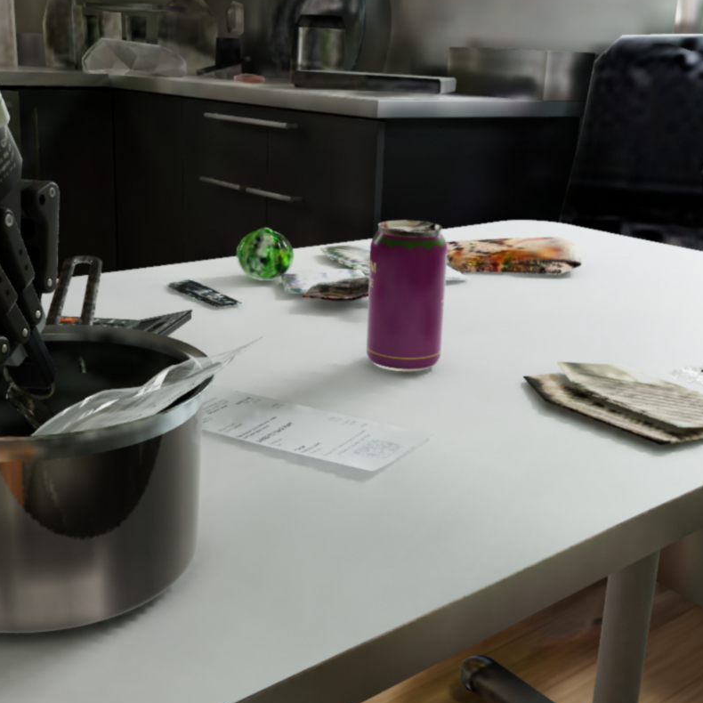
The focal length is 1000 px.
measured depth of the crumpled bag at (544, 254): 1.27 metres
lens-to-purple can at (395, 303) distance: 0.84 metres
viewer distance to the spot at pixel (700, 35): 1.90 metres
the till receipt at (355, 443) distance to camera: 0.70 metres
the spot at pixel (627, 378) depth from viewpoint: 0.85 metres
